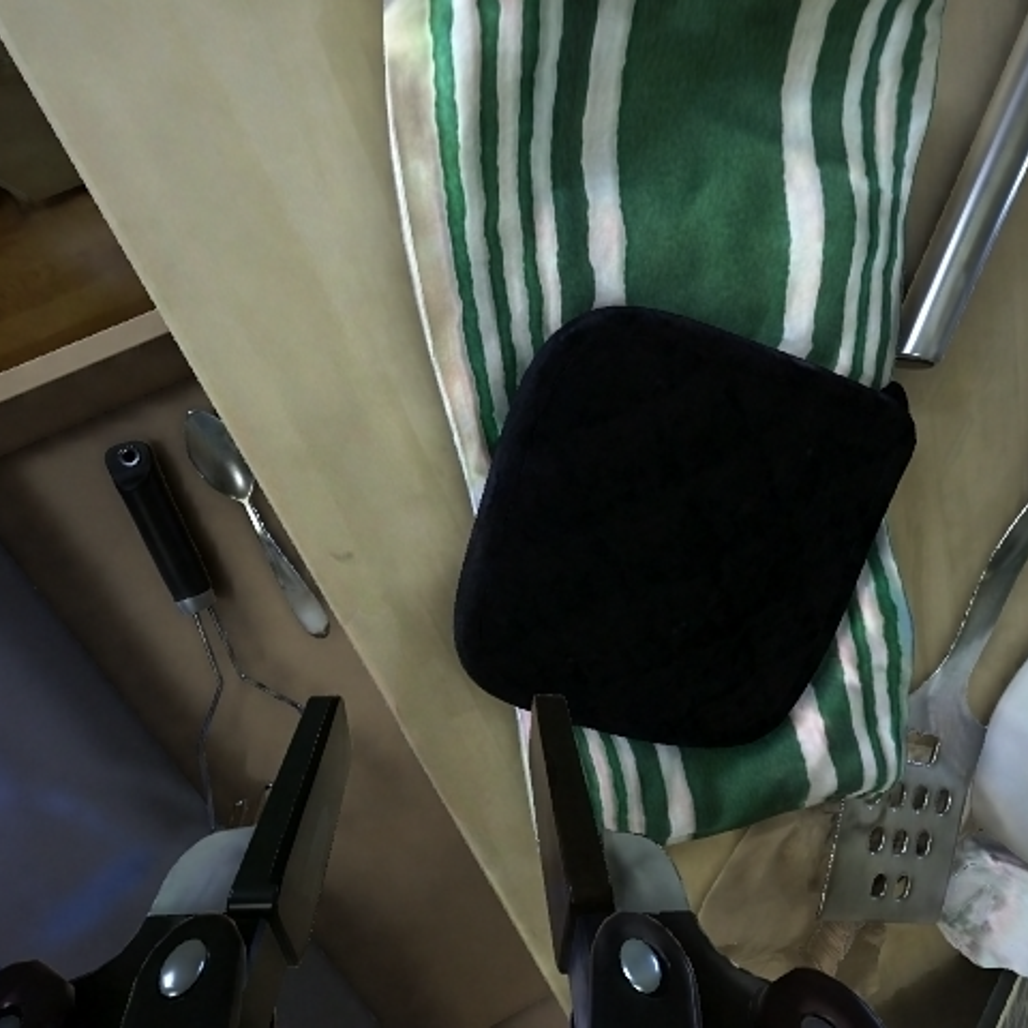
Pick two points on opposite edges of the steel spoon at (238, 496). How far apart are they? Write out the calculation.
Actual size ≈ 19.8 cm
Edge pixels: (189, 411), (320, 638)
Apparent size = √((320 − 189)² + (638 − 411)²) = 262 px
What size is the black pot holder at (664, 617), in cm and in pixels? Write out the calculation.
Actual size ≈ 15.7 cm
Edge pixels: (616, 734), (739, 336)
Apparent size = √((739 − 616)² + (734 − 336)²) = 417 px
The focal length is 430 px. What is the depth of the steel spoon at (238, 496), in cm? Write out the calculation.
Distance from the camera = focal length × actual size ÷ apparent size = 430 × 19.8 ÷ 262 = 32.5 cm
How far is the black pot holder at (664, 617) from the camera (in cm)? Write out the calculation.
Distance from the camera = focal length × actual size ÷ apparent size = 430 × 15.7 ÷ 417 = 16.2 cm
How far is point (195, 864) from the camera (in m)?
0.067
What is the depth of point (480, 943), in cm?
47.2
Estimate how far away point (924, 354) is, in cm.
17.0
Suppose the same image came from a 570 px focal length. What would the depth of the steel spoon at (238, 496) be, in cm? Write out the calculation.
Distance from the camera = focal length × actual size ÷ apparent size = 570 × 19.8 ÷ 262 = 43.1 cm
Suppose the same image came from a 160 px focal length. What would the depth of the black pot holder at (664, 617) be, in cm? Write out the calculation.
Distance from the camera = focal length × actual size ÷ apparent size = 160 × 15.7 ÷ 417 = 6.0 cm
